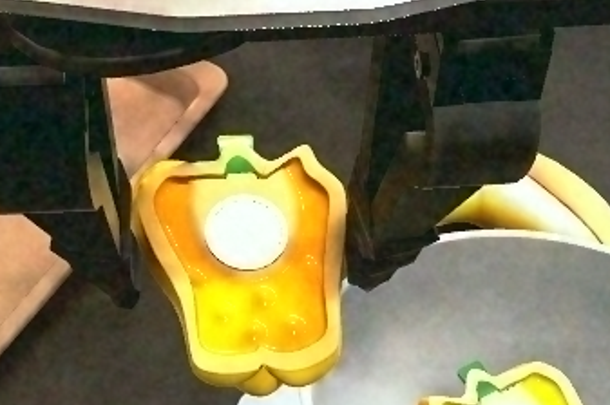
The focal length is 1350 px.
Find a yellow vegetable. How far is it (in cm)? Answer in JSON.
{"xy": [230, 282], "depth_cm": 29.2}
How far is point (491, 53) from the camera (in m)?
0.227
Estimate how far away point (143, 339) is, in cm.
43.6
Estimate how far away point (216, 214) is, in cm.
29.9
